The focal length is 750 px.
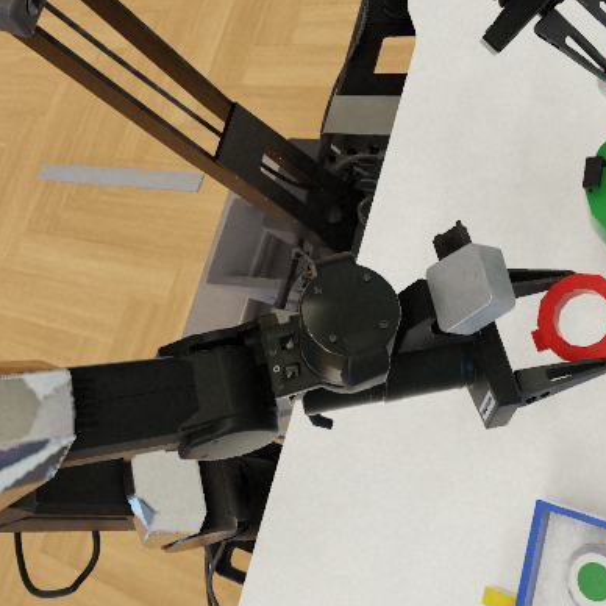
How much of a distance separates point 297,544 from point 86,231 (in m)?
1.494

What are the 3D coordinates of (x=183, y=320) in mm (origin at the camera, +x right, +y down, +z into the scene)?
(-274, 35, 1794)

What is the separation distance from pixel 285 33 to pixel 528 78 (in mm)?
1284

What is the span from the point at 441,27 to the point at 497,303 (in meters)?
0.474

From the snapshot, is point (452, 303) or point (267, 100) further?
point (267, 100)

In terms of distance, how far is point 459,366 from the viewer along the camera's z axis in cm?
49.1

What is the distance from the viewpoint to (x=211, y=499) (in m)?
0.721

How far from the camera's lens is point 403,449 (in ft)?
2.268

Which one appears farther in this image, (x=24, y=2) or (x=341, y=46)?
(x=341, y=46)

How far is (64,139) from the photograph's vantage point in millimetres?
2195

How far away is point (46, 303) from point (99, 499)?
1539 mm

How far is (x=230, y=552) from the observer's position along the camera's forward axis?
87.7 cm

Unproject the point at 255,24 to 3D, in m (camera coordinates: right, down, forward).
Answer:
(-0.128, -0.745, 1.941)

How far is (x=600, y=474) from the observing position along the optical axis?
605 mm

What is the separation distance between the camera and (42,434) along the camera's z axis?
1.400 ft

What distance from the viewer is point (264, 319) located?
0.493m

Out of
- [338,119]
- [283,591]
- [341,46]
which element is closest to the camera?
[283,591]

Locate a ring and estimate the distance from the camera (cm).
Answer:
(597, 283), 51.4 cm
